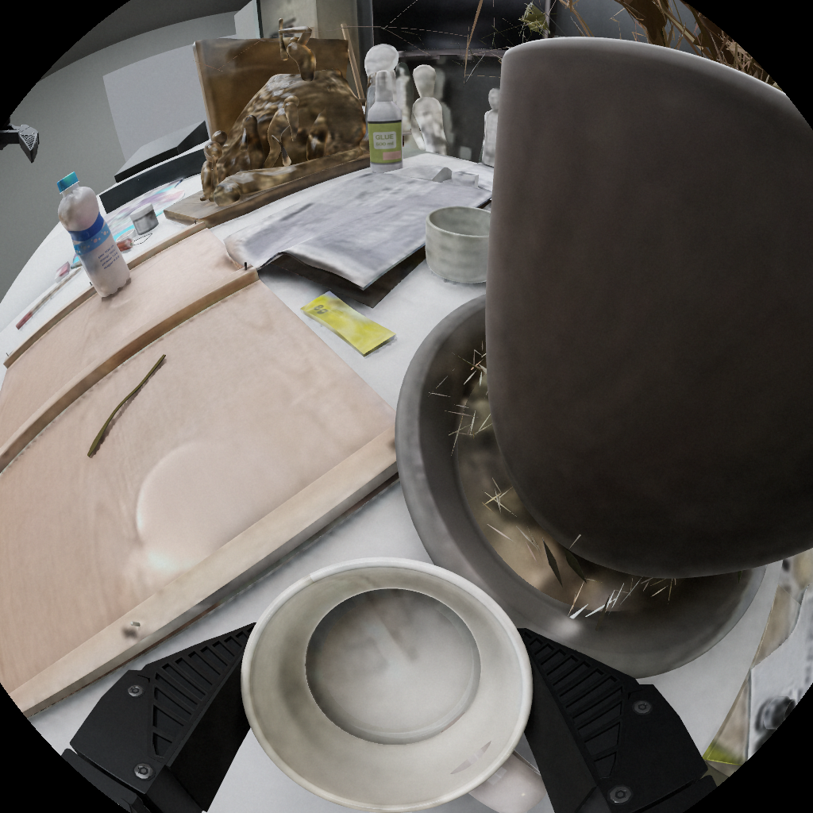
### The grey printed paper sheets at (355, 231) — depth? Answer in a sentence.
The camera is 34.3 cm from the grey printed paper sheets at (355, 231).

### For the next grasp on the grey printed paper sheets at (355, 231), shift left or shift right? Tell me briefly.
Looks like left.

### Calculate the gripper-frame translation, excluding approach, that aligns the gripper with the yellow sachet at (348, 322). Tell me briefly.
4.3 cm left and 16.2 cm up, roughly.

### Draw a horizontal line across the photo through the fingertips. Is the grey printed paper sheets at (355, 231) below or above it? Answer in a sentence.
The grey printed paper sheets at (355, 231) appears above the fingertips in the photo.

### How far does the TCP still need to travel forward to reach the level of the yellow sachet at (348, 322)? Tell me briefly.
Estimated 16.7 cm.

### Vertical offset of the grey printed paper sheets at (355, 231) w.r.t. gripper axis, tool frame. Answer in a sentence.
Move 29.0 cm up.

